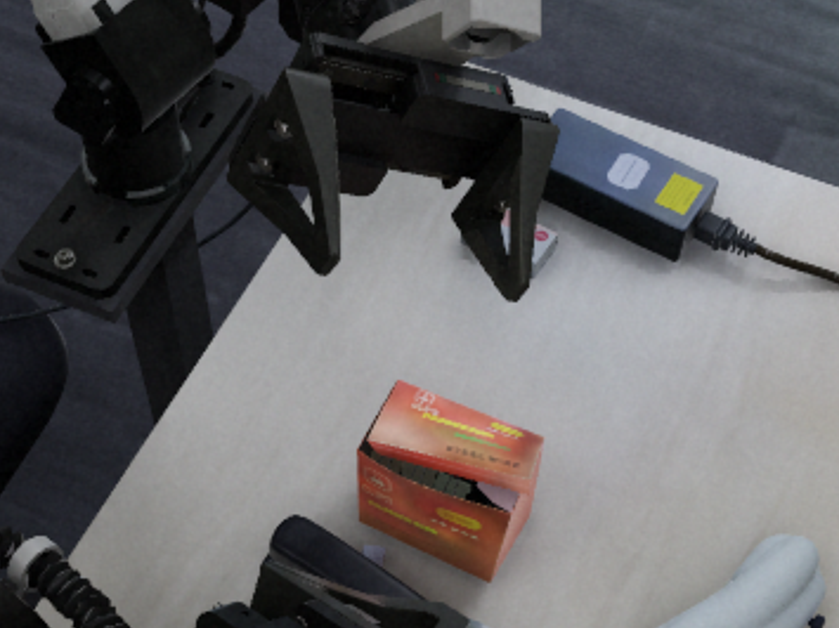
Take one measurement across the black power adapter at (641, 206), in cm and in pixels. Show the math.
Physical size ≈ 6.1 cm
Edge pixels: (627, 240), (665, 156)
Size in the image = sqrt((665 - 627)^2 + (240 - 156)^2) = 92 px
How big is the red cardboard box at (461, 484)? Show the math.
Physical size ≈ 10.7 cm
Edge pixels: (361, 439), (529, 515)
Size in the image = sqrt((529 - 361)^2 + (515 - 439)^2) = 184 px
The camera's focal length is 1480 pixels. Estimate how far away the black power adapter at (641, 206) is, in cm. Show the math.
Distance from the camera = focal length * physical size / size in the image = 1480 * 6.1 / 92 = 98.1 cm
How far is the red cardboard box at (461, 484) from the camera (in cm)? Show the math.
Distance from the camera = focal length * physical size / size in the image = 1480 * 10.7 / 184 = 86.1 cm
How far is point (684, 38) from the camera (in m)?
2.137
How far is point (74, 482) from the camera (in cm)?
171.2
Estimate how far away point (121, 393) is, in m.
1.780
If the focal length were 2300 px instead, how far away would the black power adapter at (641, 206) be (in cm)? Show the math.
Distance from the camera = focal length * physical size / size in the image = 2300 * 6.1 / 92 = 152.5 cm
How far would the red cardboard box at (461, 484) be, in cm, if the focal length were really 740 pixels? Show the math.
Distance from the camera = focal length * physical size / size in the image = 740 * 10.7 / 184 = 43.0 cm
